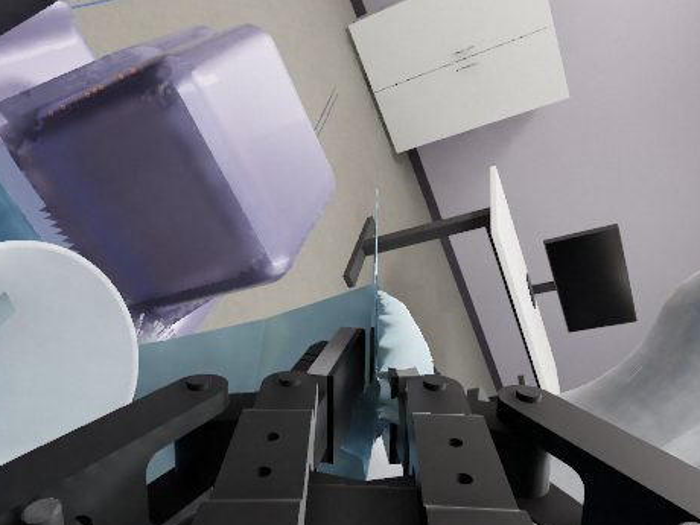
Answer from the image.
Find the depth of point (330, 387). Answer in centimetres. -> Roughly 11.8cm from the viewpoint.
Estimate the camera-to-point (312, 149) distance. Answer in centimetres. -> It's roughly 54.8cm from the lens.
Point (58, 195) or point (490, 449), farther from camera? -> I'd go with point (58, 195).
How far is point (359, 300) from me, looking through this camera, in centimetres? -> 19.3cm or so.
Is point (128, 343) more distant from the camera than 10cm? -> yes
